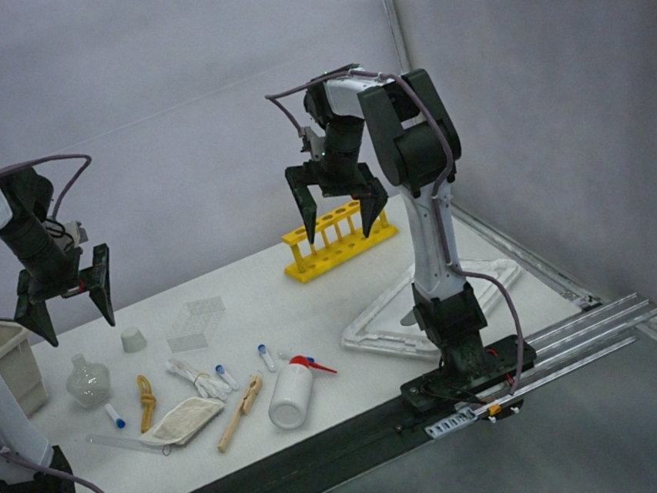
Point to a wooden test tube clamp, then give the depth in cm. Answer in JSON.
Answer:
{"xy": [224, 444], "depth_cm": 140.6}

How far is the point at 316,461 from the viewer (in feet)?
4.319

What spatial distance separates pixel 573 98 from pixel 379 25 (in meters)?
0.694

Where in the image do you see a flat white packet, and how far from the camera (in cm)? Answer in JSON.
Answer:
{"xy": [172, 426], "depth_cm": 147.3}

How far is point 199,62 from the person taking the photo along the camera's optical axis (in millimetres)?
1915

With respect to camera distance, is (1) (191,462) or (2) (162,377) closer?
(1) (191,462)

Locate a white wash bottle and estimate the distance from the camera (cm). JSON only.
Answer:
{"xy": [286, 397], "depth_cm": 138.1}

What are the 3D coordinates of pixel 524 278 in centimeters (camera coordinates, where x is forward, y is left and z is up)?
(160.4, -33.5, -5.5)

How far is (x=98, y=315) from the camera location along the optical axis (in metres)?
2.016

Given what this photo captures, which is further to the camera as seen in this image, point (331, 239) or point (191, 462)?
point (331, 239)

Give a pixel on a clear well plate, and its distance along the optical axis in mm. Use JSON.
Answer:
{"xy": [192, 338], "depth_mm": 1709}

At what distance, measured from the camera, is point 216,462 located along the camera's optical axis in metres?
1.387

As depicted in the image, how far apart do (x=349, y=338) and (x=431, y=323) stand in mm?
266

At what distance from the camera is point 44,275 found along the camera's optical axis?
1.363m

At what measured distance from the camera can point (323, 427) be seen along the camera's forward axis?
1.386 m

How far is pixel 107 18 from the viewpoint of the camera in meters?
1.832

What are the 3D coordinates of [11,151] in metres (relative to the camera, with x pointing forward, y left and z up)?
(1.854, 0.622, 0.186)

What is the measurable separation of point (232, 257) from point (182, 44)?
0.472 metres

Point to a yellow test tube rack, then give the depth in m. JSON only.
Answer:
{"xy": [337, 251], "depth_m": 1.891}

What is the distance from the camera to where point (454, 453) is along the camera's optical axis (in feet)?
4.098

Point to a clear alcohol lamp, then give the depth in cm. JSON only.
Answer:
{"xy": [86, 385], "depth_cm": 161.0}

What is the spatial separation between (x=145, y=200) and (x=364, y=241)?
469mm

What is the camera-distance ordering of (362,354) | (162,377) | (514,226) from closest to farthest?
(362,354) < (162,377) < (514,226)
